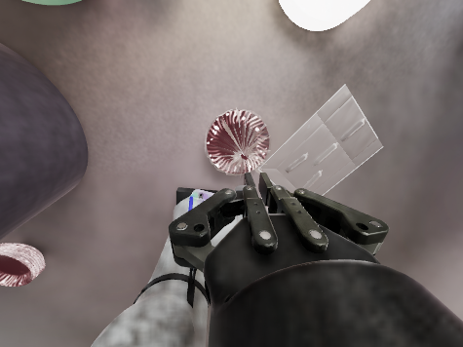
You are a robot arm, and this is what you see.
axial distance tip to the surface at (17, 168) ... 80 millimeters.
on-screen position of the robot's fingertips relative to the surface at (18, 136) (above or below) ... Below.
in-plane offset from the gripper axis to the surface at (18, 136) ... 365 millimeters to the left and 36 millimeters up.
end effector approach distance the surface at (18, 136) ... 101 millimeters.
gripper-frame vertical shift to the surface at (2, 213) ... 74 millimeters down.
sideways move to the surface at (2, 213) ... 384 millimeters to the left.
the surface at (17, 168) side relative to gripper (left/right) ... Left.
